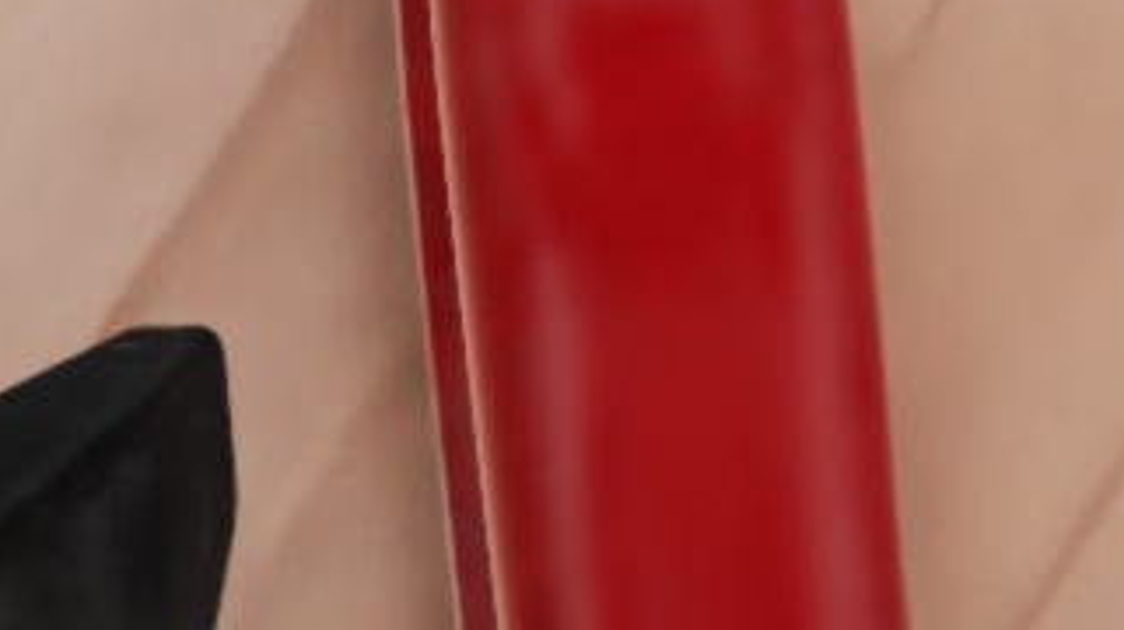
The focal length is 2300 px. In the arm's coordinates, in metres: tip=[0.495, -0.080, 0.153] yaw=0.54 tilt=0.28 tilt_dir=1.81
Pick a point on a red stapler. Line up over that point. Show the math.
Red stapler: at (614, 134)
Going straight down, the gripper lands at: (778, 242)
Gap right in the picture ≈ -0.013 m
Gap up in the picture ≈ 0.008 m
Picture right, in the arm's axes = (cos(yaw), sin(yaw)) = (cos(0.54), sin(0.54)) = (0.858, 0.514)
Picture up, in the arm's axes = (-sin(yaw), cos(yaw)) = (-0.514, 0.858)
Move = gap right · picture right + gap up · picture up = -0.013 · (0.858, 0.514) + 0.008 · (-0.514, 0.858) = (-0.015, 0.000) m
Goal = tip + move = (0.495, -0.080) + (-0.015, 0.000) = (0.480, -0.080) m
Distance to move = √((-0.015)² + 0.000²) = 0.015 m
Lined up before the move (within 0.02 m)? 0.015 < 0.02, so yes
